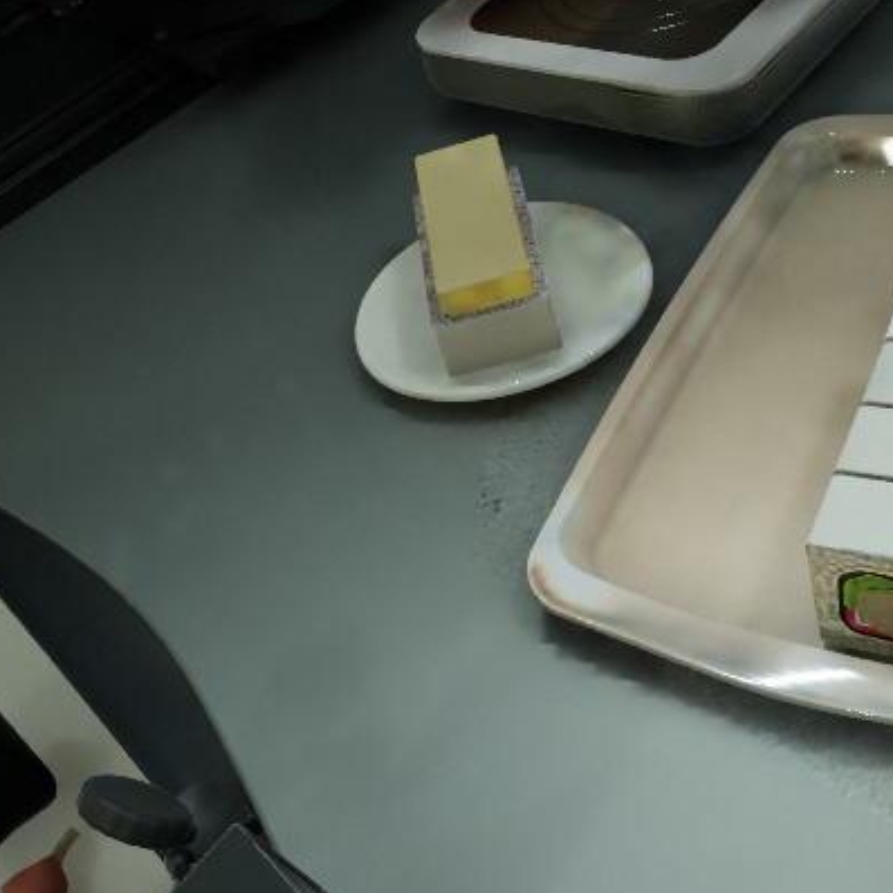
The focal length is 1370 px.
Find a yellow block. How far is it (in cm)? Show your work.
Position in the image: (485, 218)
Edges: (426, 237), (515, 214)
Size in pixels = √((515 − 426)² + (237 − 214)²) = 92 px
Real size ≈ 2.9 cm
Depth = focal length × real size ÷ size in pixels = 1370 × 2.9 ÷ 92 = 43.2 cm
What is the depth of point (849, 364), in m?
0.388
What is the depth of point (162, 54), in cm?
65.2
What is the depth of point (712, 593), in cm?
34.7
